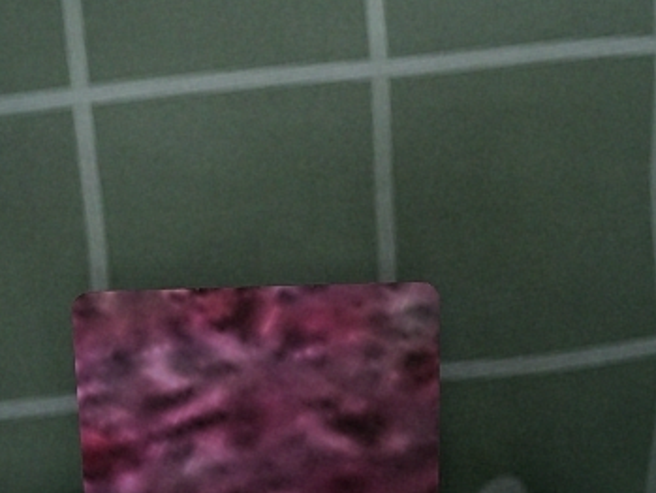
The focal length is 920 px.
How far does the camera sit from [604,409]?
155 millimetres

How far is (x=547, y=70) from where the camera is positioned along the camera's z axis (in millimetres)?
150

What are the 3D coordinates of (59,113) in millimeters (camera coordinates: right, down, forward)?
(-43, -21, 147)

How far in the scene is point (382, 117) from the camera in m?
0.149

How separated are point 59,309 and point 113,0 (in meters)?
0.050

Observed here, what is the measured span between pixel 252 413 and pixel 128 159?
1.79 inches

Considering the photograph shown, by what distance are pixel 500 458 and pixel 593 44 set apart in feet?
0.229

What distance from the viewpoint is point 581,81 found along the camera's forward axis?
0.150 meters

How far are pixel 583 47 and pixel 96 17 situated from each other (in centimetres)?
7.8

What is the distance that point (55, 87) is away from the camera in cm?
14.7

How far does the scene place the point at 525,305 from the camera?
0.153 m

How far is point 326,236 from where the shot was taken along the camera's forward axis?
150 mm

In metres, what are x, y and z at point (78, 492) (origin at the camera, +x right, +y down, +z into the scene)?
(-0.041, 0.040, 0.152)

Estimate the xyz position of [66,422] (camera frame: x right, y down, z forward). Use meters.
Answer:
(-0.043, 0.029, 0.151)

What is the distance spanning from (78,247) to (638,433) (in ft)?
0.321

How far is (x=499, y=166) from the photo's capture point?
0.495 ft

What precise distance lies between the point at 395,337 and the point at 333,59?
4.6cm

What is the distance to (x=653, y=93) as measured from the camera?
0.496 feet
